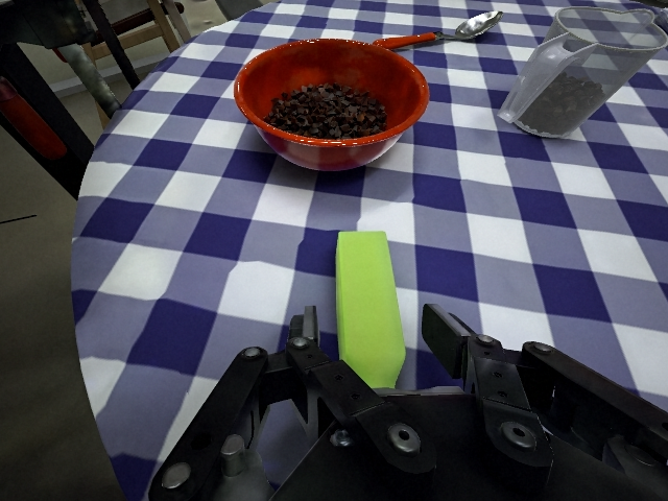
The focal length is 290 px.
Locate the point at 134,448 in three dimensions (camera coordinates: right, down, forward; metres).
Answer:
(-0.107, 0.105, 0.147)

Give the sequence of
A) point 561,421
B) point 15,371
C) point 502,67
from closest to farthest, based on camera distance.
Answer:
point 561,421 → point 502,67 → point 15,371

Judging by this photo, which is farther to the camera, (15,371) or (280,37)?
(15,371)

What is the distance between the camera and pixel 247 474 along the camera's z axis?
0.069 m

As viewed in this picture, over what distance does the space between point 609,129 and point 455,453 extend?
0.402m

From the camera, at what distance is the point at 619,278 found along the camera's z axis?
0.743 ft

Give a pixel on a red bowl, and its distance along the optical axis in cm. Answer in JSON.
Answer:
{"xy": [360, 64], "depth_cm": 29.4}

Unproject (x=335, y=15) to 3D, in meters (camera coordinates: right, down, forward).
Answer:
(-0.001, -0.371, 0.457)

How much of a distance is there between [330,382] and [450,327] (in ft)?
0.238

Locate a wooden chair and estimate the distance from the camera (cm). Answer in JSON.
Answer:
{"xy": [185, 36], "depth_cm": 127.2}

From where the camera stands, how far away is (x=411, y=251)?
0.744 feet

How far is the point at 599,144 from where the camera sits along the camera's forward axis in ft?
1.022

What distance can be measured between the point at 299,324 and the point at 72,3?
12.70 inches

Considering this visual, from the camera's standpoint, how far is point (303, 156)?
8.87 inches

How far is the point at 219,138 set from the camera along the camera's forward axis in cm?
28.5

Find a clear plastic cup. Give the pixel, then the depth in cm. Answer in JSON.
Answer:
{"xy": [559, 97], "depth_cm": 27.6}

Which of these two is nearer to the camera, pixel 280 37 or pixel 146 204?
pixel 146 204

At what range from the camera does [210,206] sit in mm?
238

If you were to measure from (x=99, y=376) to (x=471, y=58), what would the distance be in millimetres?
516

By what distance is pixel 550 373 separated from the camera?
0.107 m
